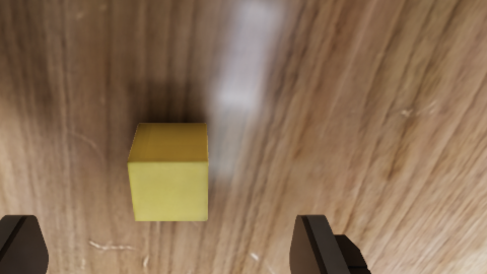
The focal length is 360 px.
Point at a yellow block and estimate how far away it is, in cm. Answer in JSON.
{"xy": [178, 156], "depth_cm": 11.5}
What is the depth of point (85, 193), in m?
0.154
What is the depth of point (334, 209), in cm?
16.0
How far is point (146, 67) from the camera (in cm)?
12.4
